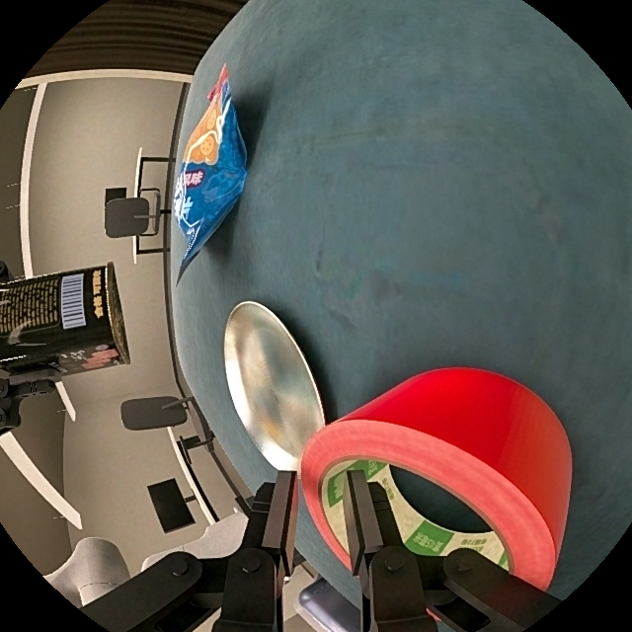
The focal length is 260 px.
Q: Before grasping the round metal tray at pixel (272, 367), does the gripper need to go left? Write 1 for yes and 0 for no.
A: 1
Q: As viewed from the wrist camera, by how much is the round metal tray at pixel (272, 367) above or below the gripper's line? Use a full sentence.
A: In the tool frame, the up-or-down offset from the tool line to the round metal tray at pixel (272, 367) is 1.3 cm up.
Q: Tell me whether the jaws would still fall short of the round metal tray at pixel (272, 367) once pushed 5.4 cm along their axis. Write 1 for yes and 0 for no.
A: 1
